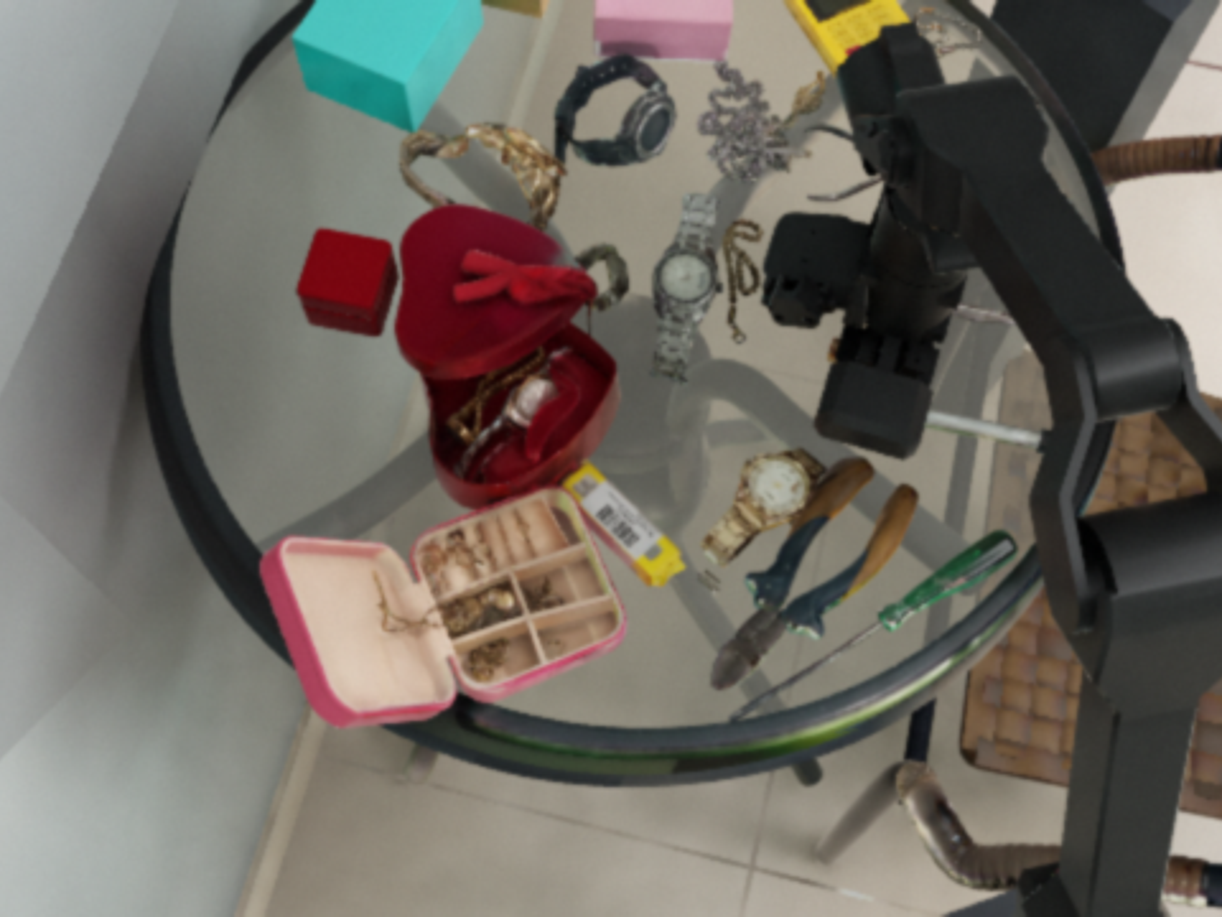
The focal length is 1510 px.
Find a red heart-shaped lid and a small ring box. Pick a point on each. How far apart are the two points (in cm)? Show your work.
Red heart-shaped lid: pixel (492, 289), depth: about 95.8 cm
Small ring box: pixel (360, 268), depth: about 98.3 cm
Gap in the image plane: about 9.0 cm
Depth gap = 98.3 - 95.8 = 2.5 cm
Distance = sqrt(gap in the image plane^2 + depth gap^2) = sqrt(9.0^2 + 2.5^2) = 9.3 cm
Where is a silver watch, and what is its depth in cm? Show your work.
Pixel: (673, 294)
Edges: (651, 287), (722, 289)
Apparent span = sqrt((722 - 651)^2 + (289 - 287)^2) = 71 px
True span: about 4.7 cm
Distance = focal length * true span / apparent span = 1510 * 4.7 / 71 = 100.0 cm
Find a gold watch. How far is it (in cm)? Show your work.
Pixel: (765, 487)
Edges: (732, 560), (796, 448)
Apparent span = sqrt((796 - 732)^2 + (560 - 448)^2) = 129 px
True span: about 8.6 cm
Distance = focal length * true span / apparent span = 1510 * 8.6 / 129 = 100.7 cm
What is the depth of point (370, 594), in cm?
89.8
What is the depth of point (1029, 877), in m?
0.77
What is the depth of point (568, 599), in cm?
94.5
